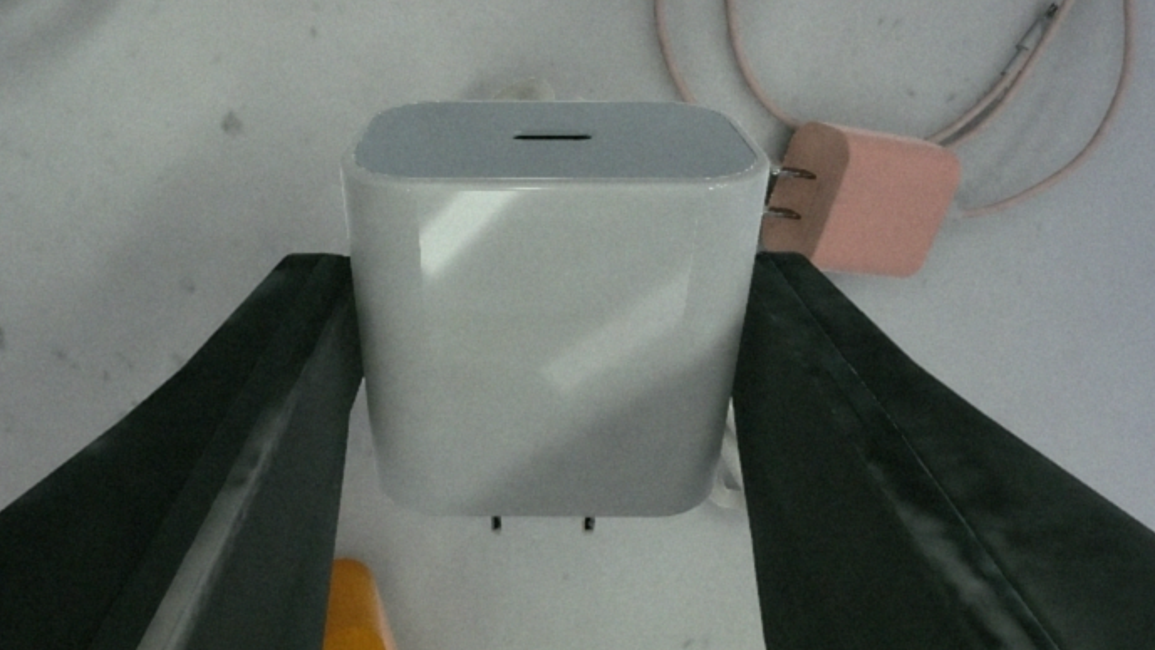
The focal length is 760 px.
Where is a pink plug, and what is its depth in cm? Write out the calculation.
Position in the image: (870, 198)
Opposite edges: (851, 272), (876, 130)
Size in the image = √((876 - 851)² + (272 - 130)²) = 144 px
True size ≈ 4.3 cm
Depth = focal length × true size / size in the image = 760 × 4.3 / 144 = 22.7 cm
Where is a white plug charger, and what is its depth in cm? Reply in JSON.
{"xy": [517, 270], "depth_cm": 7.2}
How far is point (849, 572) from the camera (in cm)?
6.0
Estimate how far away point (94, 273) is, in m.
0.19
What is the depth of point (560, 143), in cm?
7.8
